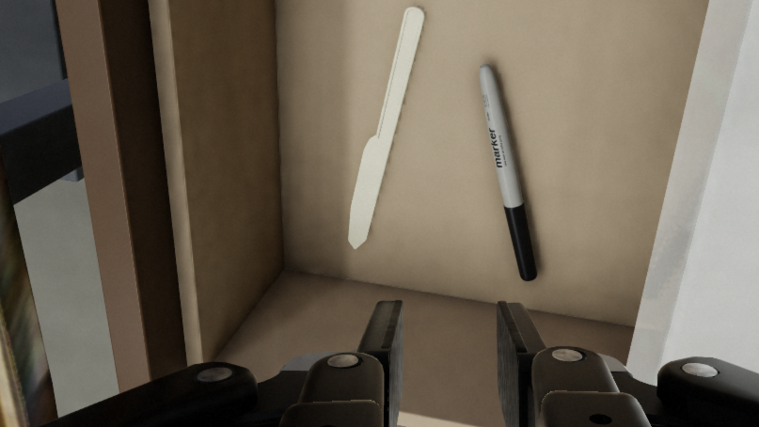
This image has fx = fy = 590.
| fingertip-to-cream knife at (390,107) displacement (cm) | left by 3, up by 7 and forward by 21 |
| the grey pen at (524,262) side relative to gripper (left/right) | right |
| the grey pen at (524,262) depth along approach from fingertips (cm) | 22 |
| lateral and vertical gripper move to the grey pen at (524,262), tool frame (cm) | right by 5 and down by 3 |
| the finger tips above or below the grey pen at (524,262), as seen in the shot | below |
